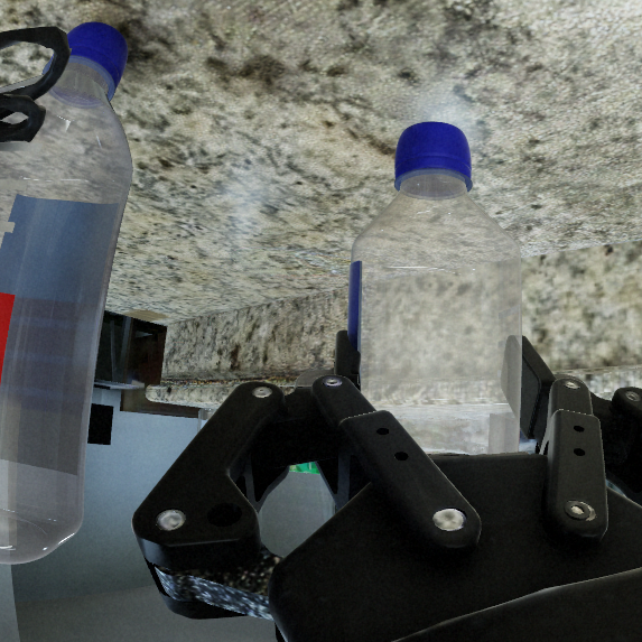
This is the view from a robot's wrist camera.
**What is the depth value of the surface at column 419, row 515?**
~6.9 cm

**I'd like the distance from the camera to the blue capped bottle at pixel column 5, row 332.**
~9.1 cm

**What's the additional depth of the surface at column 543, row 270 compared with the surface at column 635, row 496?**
~21.5 cm

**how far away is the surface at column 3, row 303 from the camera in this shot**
~9.1 cm

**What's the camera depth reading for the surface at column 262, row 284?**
~44.4 cm

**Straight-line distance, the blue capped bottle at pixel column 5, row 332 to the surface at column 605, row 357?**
~32.8 cm

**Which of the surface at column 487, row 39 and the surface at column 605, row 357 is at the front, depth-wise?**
The surface at column 487, row 39

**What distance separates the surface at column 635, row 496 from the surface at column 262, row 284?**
~38.4 cm

